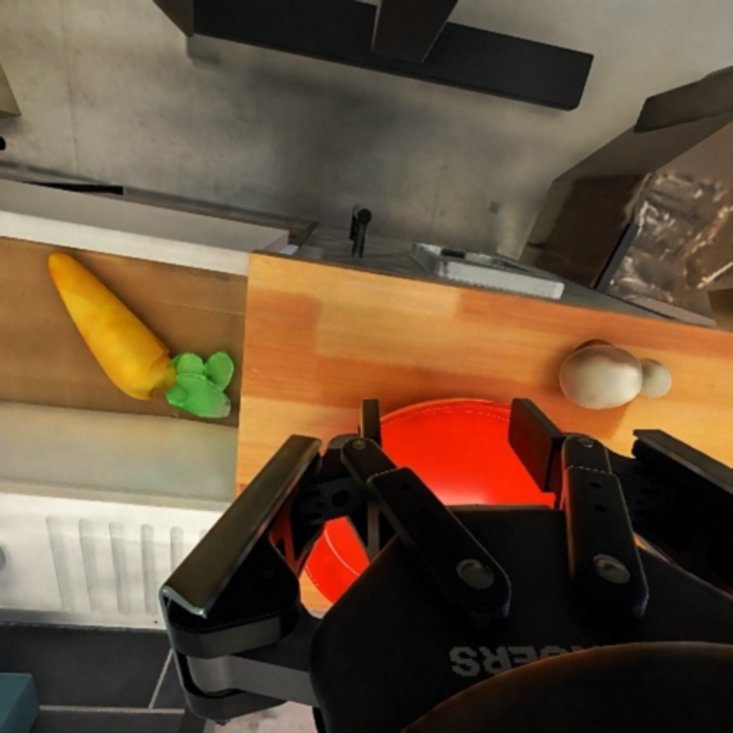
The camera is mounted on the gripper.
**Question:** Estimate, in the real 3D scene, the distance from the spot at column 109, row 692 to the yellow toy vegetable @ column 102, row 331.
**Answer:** 23.1 centimeters

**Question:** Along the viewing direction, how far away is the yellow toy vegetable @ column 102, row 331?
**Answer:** 25.8 centimeters

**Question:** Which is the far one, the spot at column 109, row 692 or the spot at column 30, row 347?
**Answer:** the spot at column 30, row 347

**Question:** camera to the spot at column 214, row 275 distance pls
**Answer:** 27.9 centimeters

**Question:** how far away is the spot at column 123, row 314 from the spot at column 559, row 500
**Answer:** 28.2 centimeters

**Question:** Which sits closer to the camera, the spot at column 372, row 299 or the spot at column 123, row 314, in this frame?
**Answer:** the spot at column 372, row 299

